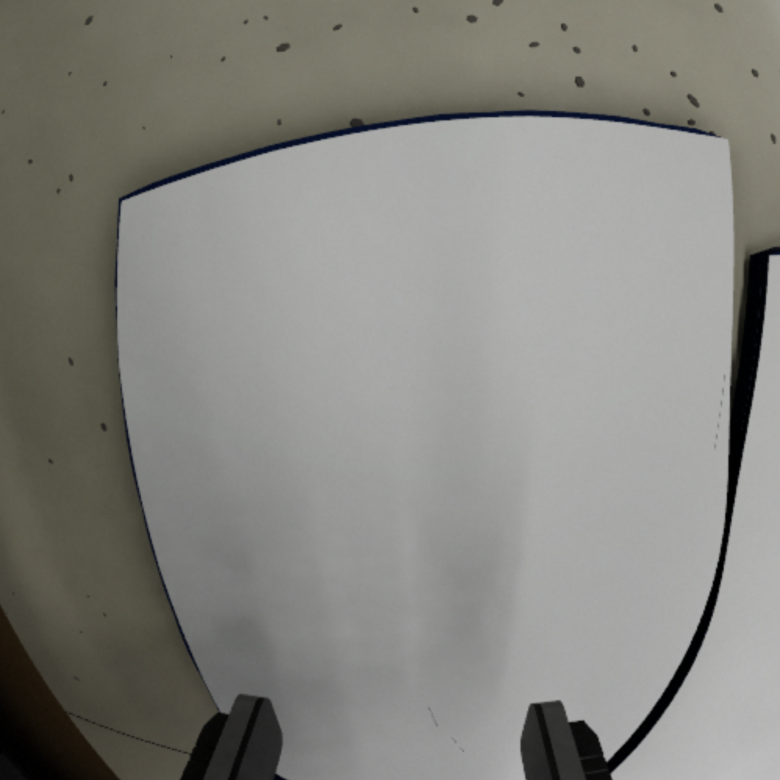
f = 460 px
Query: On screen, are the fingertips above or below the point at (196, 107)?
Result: Below.
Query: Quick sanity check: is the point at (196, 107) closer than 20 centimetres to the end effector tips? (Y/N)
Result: Y.
